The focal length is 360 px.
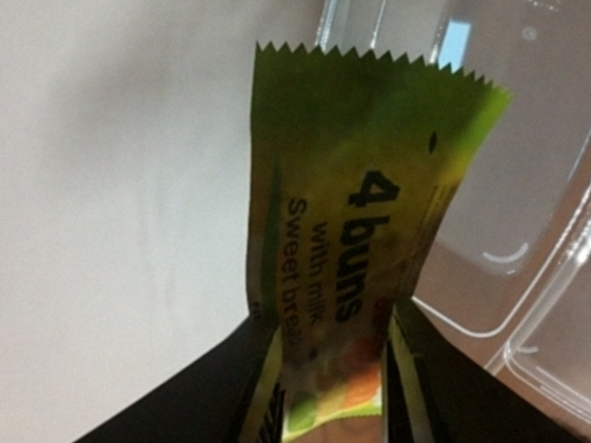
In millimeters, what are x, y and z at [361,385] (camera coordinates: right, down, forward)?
(20, 51, 101)

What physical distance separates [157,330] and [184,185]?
0.370 ft

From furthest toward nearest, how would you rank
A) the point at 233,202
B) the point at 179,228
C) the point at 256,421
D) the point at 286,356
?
the point at 233,202, the point at 179,228, the point at 286,356, the point at 256,421

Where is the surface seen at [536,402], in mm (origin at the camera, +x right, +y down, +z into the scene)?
(179, 143, 204)

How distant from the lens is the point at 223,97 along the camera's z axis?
0.653ft

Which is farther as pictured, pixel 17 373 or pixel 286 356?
pixel 17 373

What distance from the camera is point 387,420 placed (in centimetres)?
7.6

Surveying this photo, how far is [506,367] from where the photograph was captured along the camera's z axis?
21.8 centimetres

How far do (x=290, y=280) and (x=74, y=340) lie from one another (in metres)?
0.196

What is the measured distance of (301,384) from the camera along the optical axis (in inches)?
3.41

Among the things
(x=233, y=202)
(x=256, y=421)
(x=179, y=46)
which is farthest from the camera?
(x=233, y=202)

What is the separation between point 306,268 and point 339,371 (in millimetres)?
38

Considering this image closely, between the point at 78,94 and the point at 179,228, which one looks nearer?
the point at 78,94

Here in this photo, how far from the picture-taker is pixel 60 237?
16.1 cm

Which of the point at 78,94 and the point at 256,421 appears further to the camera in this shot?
the point at 78,94

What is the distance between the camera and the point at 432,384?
0.159 feet

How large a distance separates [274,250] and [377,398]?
8.3 cm

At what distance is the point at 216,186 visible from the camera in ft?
0.745

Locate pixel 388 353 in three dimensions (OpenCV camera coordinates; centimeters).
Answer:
(2.3, 3.4, 8.4)

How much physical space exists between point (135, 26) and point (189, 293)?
0.591 feet

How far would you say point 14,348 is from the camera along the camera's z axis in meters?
0.158

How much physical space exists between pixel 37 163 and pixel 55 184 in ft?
0.049

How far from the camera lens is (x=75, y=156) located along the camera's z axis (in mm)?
151
